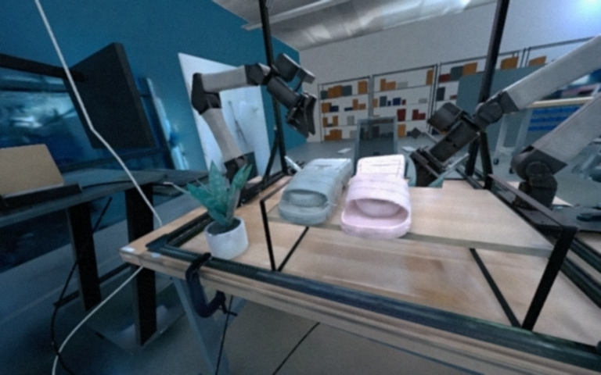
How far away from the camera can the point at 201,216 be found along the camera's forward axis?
72.1 centimetres

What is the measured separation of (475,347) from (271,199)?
0.70m

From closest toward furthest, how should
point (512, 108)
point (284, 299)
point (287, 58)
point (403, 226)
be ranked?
1. point (403, 226)
2. point (284, 299)
3. point (512, 108)
4. point (287, 58)

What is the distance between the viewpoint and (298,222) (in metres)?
0.32

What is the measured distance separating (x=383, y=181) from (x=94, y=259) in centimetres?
175.1

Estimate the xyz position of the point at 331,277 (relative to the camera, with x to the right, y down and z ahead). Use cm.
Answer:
(6.4, 18.7, 41.3)

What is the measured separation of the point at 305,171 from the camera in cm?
41.2

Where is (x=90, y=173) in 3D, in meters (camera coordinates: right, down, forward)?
(-1.074, -0.070, 1.020)

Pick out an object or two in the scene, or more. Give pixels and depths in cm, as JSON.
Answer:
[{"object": "wooden shelf", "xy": [455, 225], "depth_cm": 29.4}, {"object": "green plant", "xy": [226, 231], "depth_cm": 49.2}, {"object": "pink slipper", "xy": [356, 226], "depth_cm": 26.4}, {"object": "grey slipper", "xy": [312, 181], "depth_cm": 37.2}]

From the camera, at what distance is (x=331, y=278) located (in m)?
0.41

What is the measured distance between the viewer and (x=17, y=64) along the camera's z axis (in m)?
0.60

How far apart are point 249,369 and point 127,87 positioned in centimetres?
133.8

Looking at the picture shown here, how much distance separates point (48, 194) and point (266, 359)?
1142 mm

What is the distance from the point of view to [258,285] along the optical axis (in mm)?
412

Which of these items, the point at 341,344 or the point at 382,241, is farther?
the point at 341,344

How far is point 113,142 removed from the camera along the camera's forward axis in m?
0.86

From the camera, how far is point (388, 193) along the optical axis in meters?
0.30

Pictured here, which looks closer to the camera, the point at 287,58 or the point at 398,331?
the point at 398,331
